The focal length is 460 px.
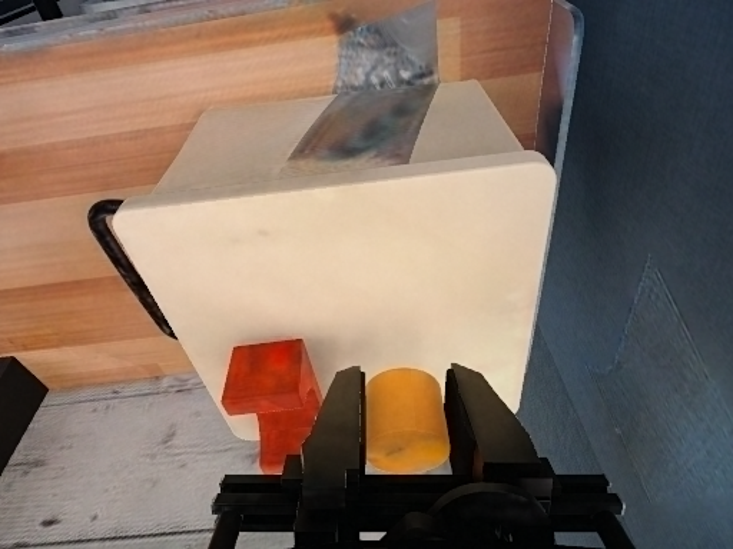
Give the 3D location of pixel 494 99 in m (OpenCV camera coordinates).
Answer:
(0.066, -0.091, 0.236)

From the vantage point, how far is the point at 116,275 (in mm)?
302

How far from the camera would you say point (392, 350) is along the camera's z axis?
0.666 ft

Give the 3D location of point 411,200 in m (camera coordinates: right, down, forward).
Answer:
(0.015, -0.025, 0.152)

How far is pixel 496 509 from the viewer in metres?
0.10

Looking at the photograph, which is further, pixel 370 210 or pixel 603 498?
pixel 370 210

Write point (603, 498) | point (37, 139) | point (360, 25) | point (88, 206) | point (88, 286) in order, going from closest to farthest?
point (603, 498), point (360, 25), point (37, 139), point (88, 206), point (88, 286)

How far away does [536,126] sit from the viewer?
0.810 ft

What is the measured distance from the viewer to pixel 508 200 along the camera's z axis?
0.505 ft

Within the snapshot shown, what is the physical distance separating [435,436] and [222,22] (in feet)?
0.65

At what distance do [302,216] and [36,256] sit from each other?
9.10 inches

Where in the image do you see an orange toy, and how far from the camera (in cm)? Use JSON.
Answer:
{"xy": [404, 433], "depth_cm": 13.6}

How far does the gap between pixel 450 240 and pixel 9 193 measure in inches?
10.02

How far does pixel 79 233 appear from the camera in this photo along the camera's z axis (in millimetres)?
280

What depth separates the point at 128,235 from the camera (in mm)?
157

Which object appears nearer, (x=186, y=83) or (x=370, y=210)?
(x=370, y=210)

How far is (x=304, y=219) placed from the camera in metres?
0.15

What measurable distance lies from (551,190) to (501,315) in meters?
0.06
